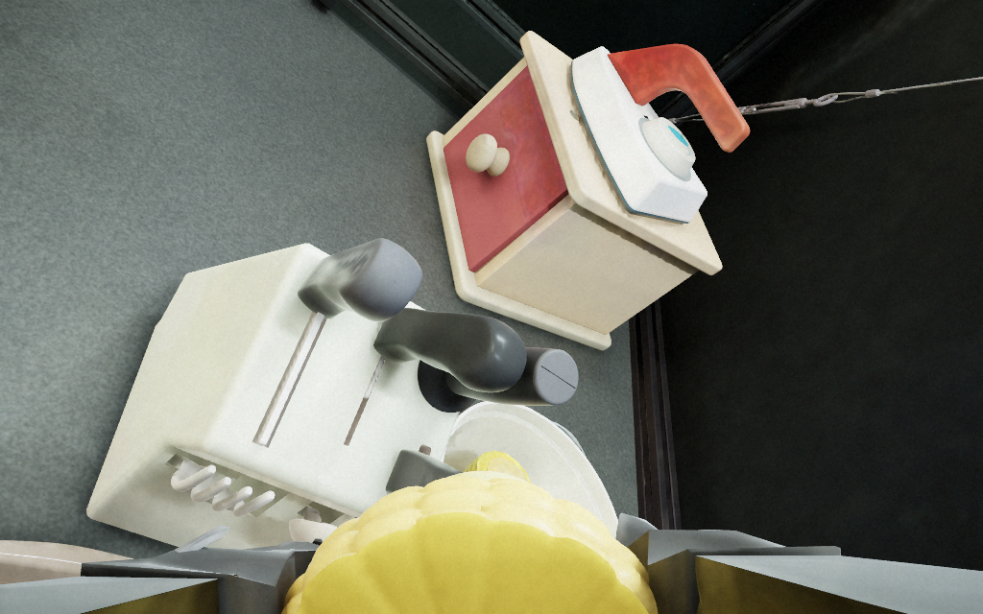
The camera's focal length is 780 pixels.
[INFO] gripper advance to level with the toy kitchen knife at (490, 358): 3.8 in
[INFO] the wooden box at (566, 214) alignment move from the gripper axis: Right: 1.8 in, up: 1.2 in
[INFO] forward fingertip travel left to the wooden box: 14.7 in
